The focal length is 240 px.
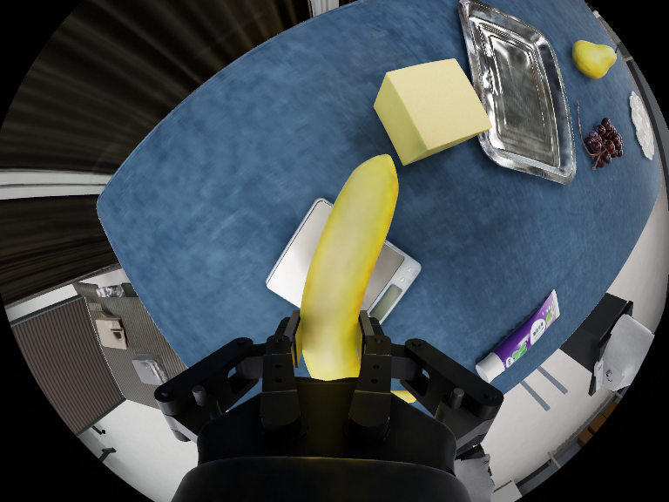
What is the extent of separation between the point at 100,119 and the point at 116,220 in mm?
152

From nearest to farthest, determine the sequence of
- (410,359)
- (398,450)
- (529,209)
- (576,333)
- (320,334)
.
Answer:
(398,450), (410,359), (320,334), (529,209), (576,333)

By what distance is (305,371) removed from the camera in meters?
0.266

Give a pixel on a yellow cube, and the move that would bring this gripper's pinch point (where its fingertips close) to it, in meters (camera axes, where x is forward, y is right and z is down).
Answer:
(424,100), offset (-0.005, 0.070, -0.163)

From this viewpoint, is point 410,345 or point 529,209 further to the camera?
point 529,209

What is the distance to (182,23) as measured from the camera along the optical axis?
164mm

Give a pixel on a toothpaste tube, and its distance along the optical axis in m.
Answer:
(524, 333), 0.239 m

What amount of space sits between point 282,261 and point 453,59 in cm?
24.0

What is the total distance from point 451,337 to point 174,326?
1.138ft

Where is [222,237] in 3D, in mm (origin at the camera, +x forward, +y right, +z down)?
(239, -118, -14)

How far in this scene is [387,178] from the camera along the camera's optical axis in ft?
0.411

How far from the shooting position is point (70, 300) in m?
0.478

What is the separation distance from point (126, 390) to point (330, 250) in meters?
1.113

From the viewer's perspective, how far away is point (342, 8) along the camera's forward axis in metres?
0.190

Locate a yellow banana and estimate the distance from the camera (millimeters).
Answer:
(332, 349), 137 millimeters

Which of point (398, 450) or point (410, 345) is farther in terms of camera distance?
point (410, 345)

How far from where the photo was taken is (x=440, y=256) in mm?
242

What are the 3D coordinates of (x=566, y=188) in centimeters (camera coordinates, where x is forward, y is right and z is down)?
(22.6, 32.6, -8.7)

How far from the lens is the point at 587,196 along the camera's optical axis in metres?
0.226

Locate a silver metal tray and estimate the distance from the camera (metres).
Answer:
(514, 111), 0.210 metres

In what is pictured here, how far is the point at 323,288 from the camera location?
13.2cm
